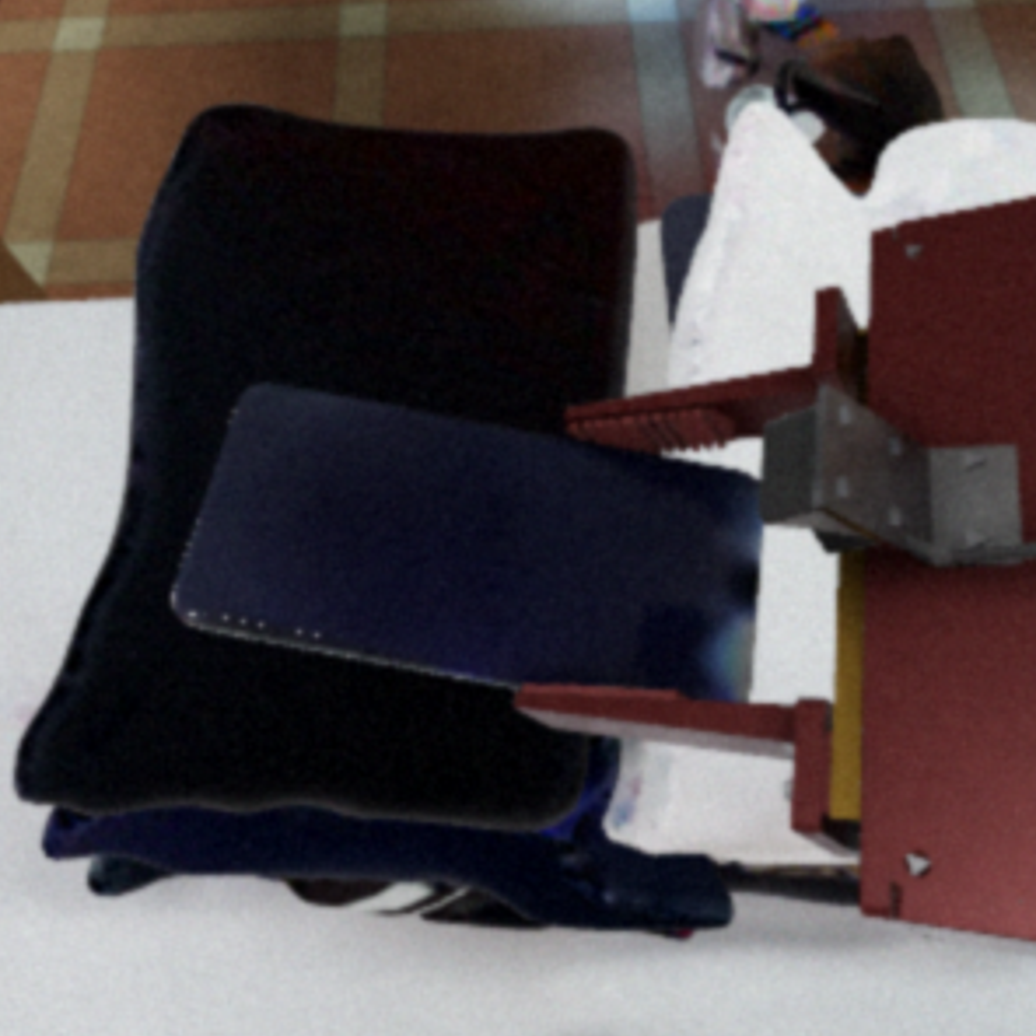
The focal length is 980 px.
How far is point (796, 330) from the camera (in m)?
0.409
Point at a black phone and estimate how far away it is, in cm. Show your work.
Location: (439, 491)
Edges: (203, 500), (758, 603)
Apparent size = √((758 - 203)² + (603 - 500)²) = 564 px
Physical size ≈ 15.7 cm
Depth = focal length × physical size / apparent size = 980 × 15.7 / 564 = 27.3 cm
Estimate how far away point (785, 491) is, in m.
0.195
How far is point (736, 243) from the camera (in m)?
0.419
